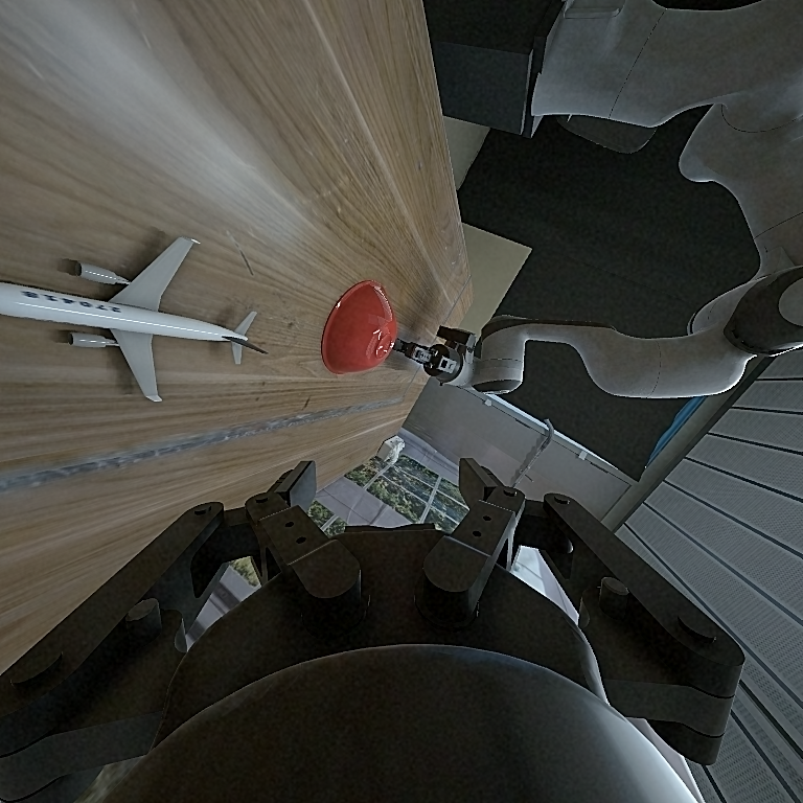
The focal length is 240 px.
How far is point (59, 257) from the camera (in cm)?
13.5
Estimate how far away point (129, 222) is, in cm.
14.9
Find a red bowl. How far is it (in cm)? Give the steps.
Location: (363, 323)
Edges: (359, 282), (359, 371)
Apparent span = 371 − 282 = 89 px
True span ≈ 13.4 cm
Depth = focal length × true span ÷ apparent span = 240 × 13.4 ÷ 89 = 36.1 cm
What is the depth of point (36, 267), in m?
0.13
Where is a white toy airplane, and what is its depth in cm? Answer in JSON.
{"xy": [137, 298], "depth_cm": 16.2}
